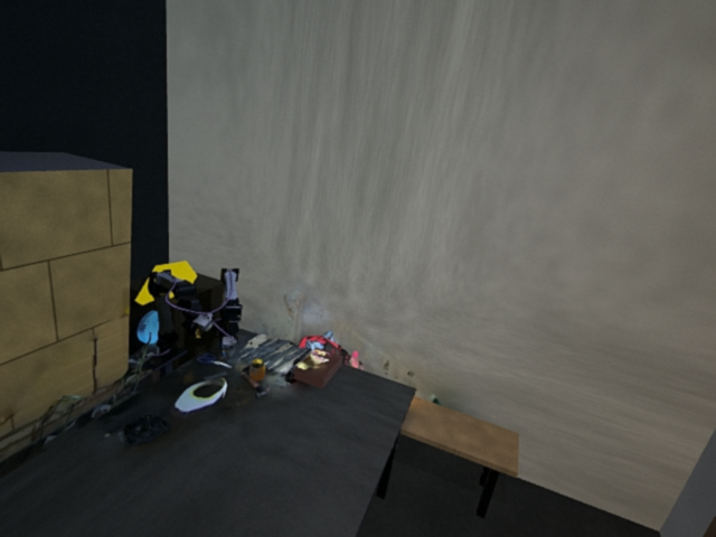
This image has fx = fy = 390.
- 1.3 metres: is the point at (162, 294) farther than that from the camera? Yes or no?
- yes
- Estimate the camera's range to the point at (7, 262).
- approx. 1.54 metres
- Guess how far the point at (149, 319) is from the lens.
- approx. 2.33 metres
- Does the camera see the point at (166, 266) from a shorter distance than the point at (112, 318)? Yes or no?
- no
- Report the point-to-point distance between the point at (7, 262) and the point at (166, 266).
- approx. 0.93 metres
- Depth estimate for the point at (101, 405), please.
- approx. 2.20 metres
